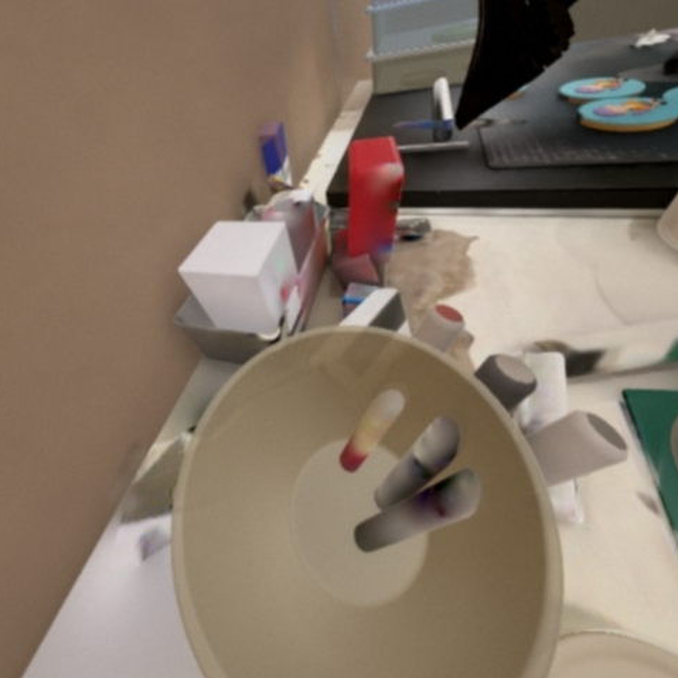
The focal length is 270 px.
Input: How much distance separates the camera from the surface at (340, 246)? (Unit: meters)
Output: About 0.246 meters.
Input: The surface at (590, 436) — depth? (Unit: meters)
Output: The camera is 0.074 meters from the surface at (590, 436).
Input: how far between the surface at (554, 98) and the surface at (507, 406)
(Unit: meters)
Output: The distance is about 0.611 meters.
Input: Identify whichever of the surface at (670, 426) and the surface at (507, 406) lies farther from the camera.
Output: Farther: the surface at (670, 426)
